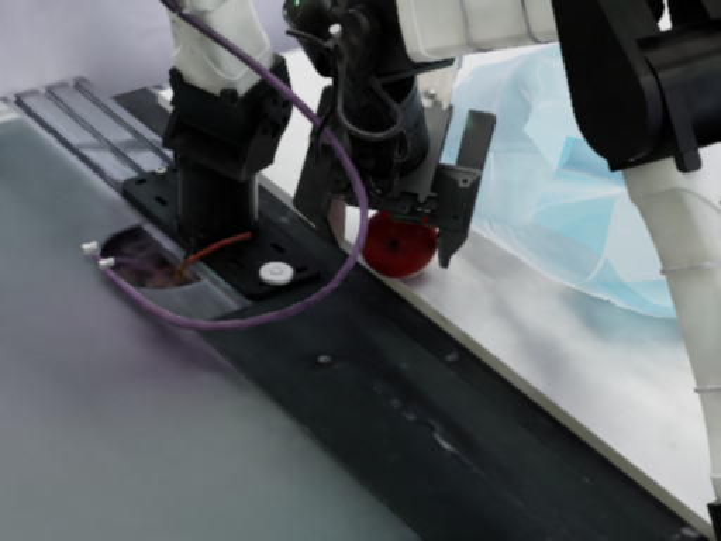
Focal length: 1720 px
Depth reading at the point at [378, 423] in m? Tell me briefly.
1.19 meters.
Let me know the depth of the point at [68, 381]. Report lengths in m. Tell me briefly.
Depth: 1.22 meters.
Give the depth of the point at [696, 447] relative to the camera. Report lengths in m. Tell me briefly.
About 1.20 meters.
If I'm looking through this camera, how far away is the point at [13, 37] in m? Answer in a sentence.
The point at [13, 37] sits about 1.54 meters away.
